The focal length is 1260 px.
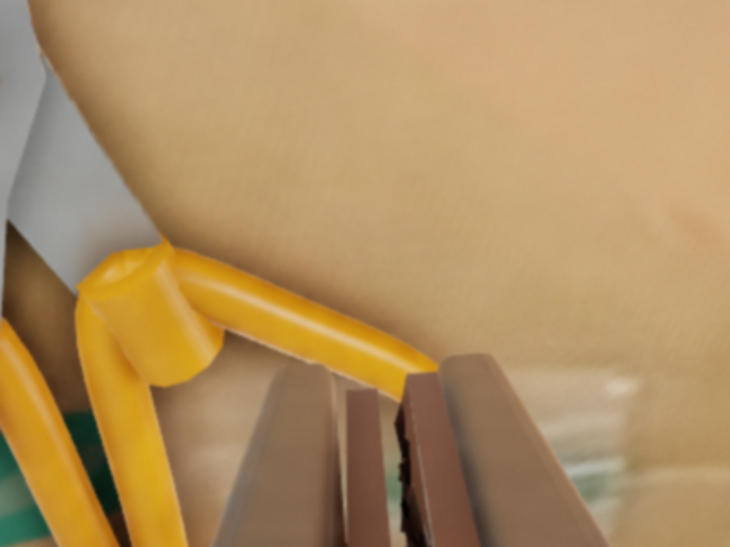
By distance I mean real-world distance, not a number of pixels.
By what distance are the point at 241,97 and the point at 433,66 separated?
2.3 cm

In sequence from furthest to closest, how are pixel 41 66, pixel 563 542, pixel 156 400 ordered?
pixel 156 400 > pixel 41 66 > pixel 563 542

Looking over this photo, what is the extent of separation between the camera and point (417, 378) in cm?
7.9

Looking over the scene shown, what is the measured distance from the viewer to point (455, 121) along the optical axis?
0.154m

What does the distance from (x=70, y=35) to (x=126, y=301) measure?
0.100 feet

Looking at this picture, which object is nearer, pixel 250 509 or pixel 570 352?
pixel 250 509

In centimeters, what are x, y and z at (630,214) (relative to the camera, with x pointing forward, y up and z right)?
(16.8, 0.8, 3.5)

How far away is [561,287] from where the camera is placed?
0.565ft

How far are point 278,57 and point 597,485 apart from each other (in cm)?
9.0

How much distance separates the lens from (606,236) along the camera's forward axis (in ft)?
0.555

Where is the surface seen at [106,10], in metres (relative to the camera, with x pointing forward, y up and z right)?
(0.137, 0.029, -0.028)

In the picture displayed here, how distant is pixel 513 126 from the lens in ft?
0.514

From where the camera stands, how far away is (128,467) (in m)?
0.164

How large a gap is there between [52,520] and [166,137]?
0.183 feet

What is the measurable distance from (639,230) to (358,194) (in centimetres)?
4.0

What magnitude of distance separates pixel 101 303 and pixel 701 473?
0.340ft

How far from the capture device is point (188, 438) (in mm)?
173

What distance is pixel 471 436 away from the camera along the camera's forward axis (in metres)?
0.066

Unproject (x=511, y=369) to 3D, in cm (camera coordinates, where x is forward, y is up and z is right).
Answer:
(17.9, -1.4, 2.1)

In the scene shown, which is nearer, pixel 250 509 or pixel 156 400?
pixel 250 509

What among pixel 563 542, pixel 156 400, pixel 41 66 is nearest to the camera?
pixel 563 542

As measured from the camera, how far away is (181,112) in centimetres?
14.6

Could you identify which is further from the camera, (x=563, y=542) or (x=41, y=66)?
(x=41, y=66)
